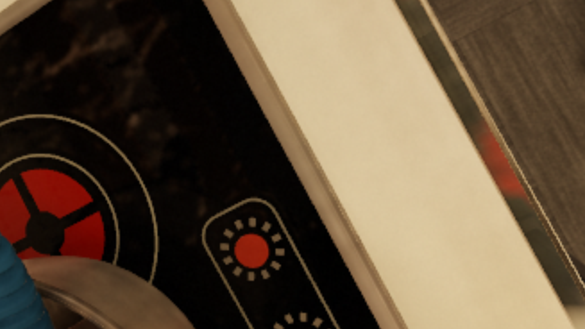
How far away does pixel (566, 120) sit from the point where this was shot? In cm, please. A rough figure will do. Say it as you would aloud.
eighty-two centimetres
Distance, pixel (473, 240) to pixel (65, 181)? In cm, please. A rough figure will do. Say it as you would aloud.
fourteen centimetres
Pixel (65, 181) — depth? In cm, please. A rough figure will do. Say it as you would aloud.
seventeen centimetres
